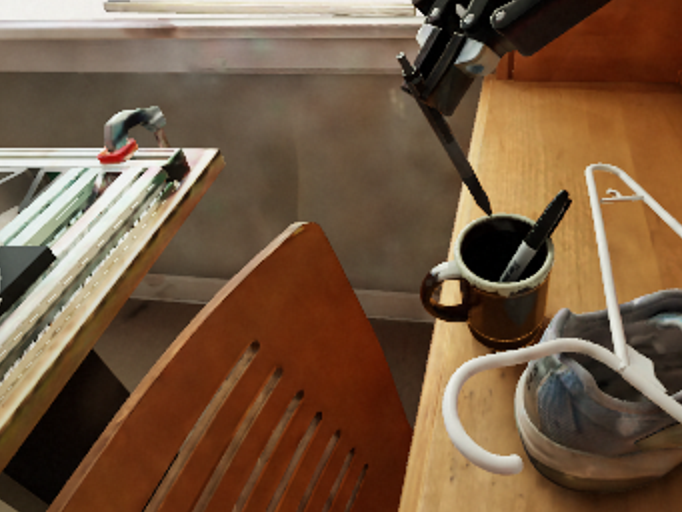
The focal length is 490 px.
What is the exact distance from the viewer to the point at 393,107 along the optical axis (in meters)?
0.855

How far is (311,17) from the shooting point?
2.510 feet

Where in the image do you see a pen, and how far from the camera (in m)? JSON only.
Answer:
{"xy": [413, 73], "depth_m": 0.216}

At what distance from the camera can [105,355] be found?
150.1cm

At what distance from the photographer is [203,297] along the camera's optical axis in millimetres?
1518

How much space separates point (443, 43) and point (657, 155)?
415mm

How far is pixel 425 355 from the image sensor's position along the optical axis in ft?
4.087

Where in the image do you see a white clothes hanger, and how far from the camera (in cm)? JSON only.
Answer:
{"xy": [637, 363], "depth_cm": 25.7}

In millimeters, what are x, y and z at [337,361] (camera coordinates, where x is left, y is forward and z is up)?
(-11, 532, -89)

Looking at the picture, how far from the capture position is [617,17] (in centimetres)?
53.6

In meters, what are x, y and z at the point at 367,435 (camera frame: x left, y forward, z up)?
(-0.045, 0.592, -0.175)

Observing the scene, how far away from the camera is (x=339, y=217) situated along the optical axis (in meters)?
1.123

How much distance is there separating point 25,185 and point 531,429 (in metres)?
0.621

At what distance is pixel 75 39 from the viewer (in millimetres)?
922

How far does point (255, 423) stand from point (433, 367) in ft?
0.497
